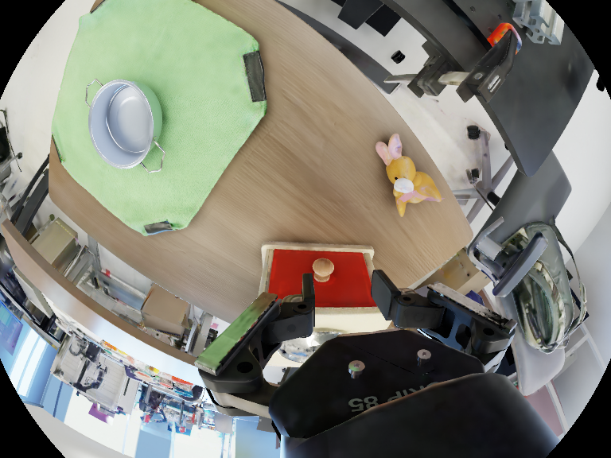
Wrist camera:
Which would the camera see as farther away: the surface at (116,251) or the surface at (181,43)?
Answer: surface at (116,251)
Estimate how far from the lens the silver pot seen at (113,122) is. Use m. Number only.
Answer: 0.180
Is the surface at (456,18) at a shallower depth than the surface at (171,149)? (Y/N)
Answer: Y
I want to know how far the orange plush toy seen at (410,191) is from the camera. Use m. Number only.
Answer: 0.203
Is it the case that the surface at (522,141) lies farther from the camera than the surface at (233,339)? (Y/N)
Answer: Y
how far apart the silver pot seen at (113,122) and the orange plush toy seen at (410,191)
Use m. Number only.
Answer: 0.340
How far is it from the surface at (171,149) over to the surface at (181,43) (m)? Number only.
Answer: 0.117
